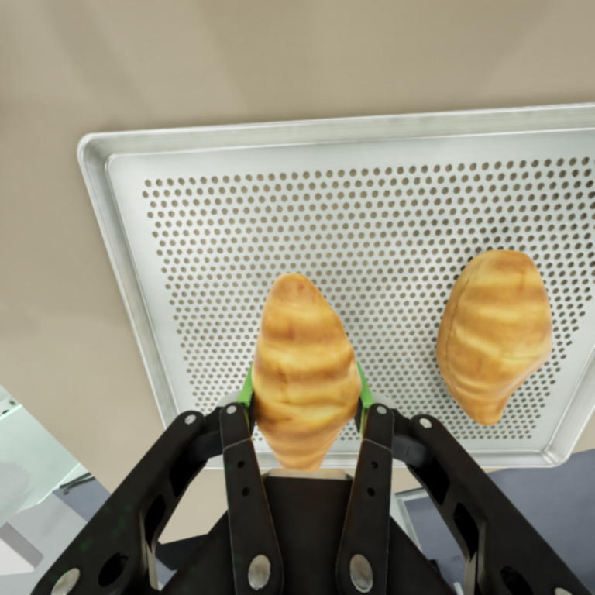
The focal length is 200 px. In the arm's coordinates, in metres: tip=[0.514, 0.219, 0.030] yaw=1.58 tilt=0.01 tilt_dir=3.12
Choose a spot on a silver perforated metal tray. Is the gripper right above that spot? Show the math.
Silver perforated metal tray: at (568, 400)
Spot straight below the gripper: (304, 344)
Error right in the picture ≈ 0.257 m
Error up in the picture ≈ -0.061 m
Picture right, in the arm's axes = (cos(yaw), sin(yaw)) = (cos(1.58), sin(1.58)) = (-0.009, 1.000)
Picture up, in the arm's axes = (-sin(yaw), cos(yaw)) = (-1.000, -0.009)
Move = error right × picture right + error up × picture up = 0.257 × (-0.009, 1.000) + (-0.061) × (-1.000, -0.009) = (0.059, 0.258) m
Goal = tip + move = (0.514, 0.219) + (0.059, 0.258) = (0.573, 0.477) m
Distance to move = √(0.059² + 0.258²) = 0.265 m
Lined up (within 0.02 m)? 0.265 ≥ 0.02, so no
